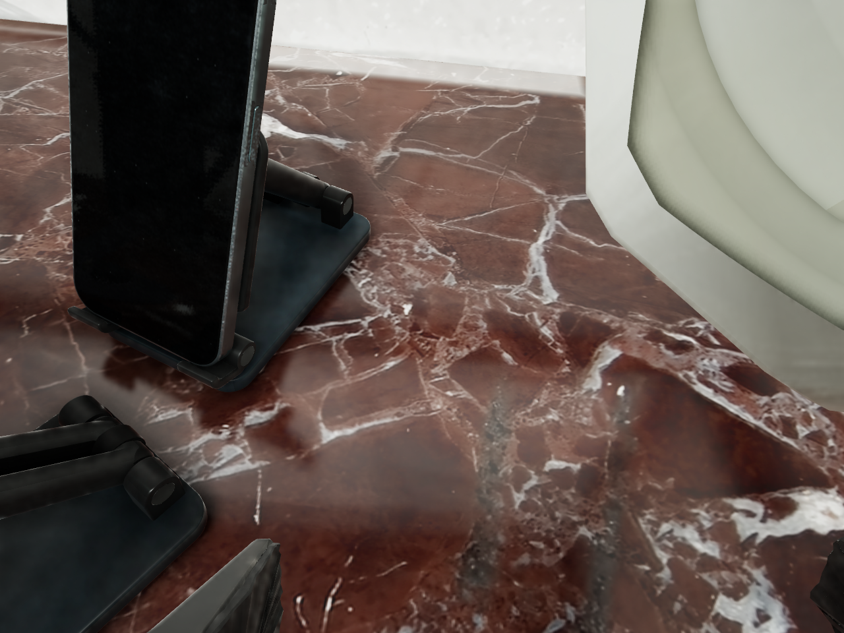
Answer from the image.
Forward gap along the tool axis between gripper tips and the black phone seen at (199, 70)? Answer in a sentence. Measured along the approach axis, the fingertips are short of the black phone seen at (199, 70) by 0.12 metres.
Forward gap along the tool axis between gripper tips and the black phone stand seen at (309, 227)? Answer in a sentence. Measured along the approach axis, the fingertips are short of the black phone stand seen at (309, 227) by 0.21 metres.
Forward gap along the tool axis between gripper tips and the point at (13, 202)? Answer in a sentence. Measured along the approach axis, the fingertips are short of the point at (13, 202) by 0.23 metres.
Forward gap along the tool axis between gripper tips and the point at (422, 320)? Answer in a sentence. Measured along the approach axis, the fingertips are short of the point at (422, 320) by 0.18 metres.
